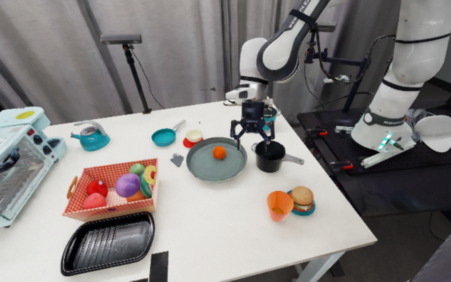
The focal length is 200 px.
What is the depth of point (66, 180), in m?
0.789
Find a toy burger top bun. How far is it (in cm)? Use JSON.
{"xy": [306, 194], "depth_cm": 61.6}
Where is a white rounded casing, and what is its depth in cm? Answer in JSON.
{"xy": [436, 134], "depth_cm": 86.5}
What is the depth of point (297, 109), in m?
2.032
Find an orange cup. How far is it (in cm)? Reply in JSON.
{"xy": [275, 209], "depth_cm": 65.4}
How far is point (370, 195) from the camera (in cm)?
68.7
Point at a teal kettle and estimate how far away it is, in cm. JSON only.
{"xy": [94, 143], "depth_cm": 89.7}
